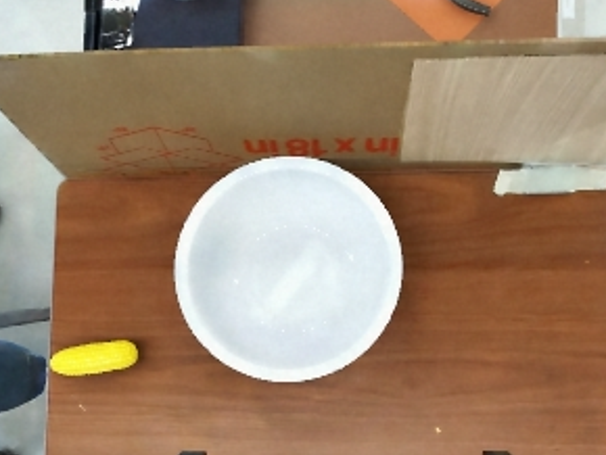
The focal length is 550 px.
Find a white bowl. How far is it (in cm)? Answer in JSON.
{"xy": [264, 241], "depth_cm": 57.7}
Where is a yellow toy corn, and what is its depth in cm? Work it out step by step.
Position in the image: (84, 362)
Opposite edges: (50, 365), (137, 351)
Size in the image = √((137 - 50)² + (365 - 351)²) = 88 px
Real size ≈ 8.8 cm
Depth = focal length · real size / size in the image = 550 · 8.8 / 88 = 55.0 cm
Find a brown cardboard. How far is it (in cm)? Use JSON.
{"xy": [199, 107], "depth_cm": 50.6}
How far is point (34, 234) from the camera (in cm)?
140.7
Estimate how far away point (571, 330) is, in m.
0.556
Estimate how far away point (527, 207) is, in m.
0.570
